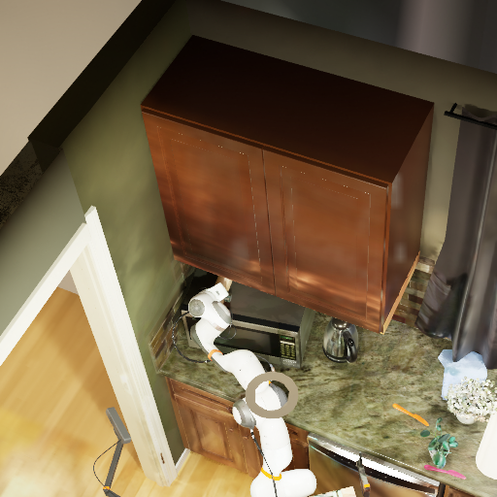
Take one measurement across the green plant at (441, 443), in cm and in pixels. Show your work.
Real size ≈ 9.0 cm
Opposite edges: (432, 440), (453, 447)
Size in the image = √((453 - 432)² + (447 - 440)²) = 22 px
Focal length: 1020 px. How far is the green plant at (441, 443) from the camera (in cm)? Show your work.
Distance = focal length · real size / size in the image = 1020 · 9.0 / 22 = 417.3 cm
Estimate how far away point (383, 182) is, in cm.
325.3
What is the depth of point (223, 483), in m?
5.145
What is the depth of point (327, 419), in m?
4.305
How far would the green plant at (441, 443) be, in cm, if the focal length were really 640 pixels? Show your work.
Distance = focal length · real size / size in the image = 640 · 9.0 / 22 = 261.8 cm
